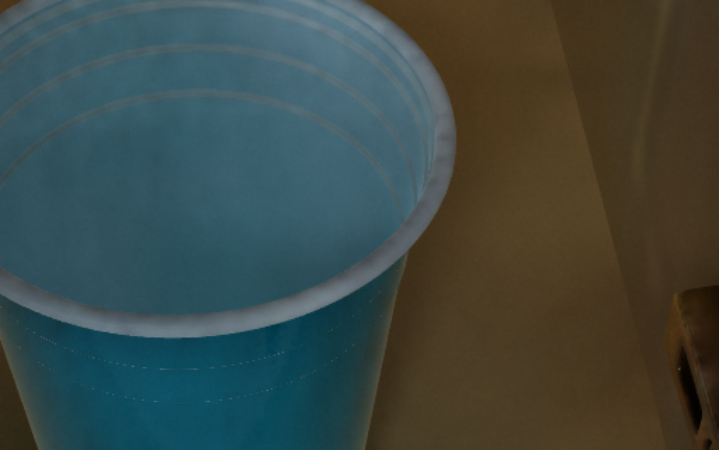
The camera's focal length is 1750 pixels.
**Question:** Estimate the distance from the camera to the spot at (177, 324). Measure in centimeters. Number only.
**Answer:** 27.6

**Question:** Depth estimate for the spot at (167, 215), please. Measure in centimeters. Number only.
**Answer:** 37.6

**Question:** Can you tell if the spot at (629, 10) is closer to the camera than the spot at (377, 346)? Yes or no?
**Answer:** no

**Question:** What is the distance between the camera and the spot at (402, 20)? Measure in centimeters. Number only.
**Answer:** 51.3

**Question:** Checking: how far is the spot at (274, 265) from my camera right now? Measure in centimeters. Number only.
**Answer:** 38.3

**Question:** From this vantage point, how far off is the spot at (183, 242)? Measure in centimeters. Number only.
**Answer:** 38.2

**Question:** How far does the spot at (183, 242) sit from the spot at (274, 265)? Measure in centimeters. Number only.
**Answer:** 2.0

